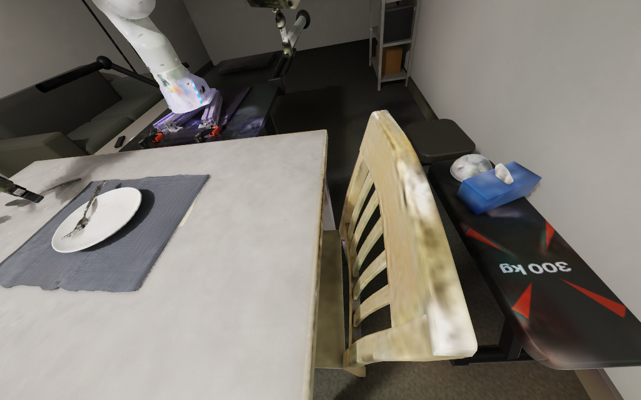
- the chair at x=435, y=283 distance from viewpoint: 19.9 centimetres
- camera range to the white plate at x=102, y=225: 51.6 centimetres
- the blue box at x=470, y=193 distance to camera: 75.8 centimetres
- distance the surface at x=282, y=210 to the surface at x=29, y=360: 47.7 centimetres
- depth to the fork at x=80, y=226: 52.4 centimetres
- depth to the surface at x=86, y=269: 44.6 centimetres
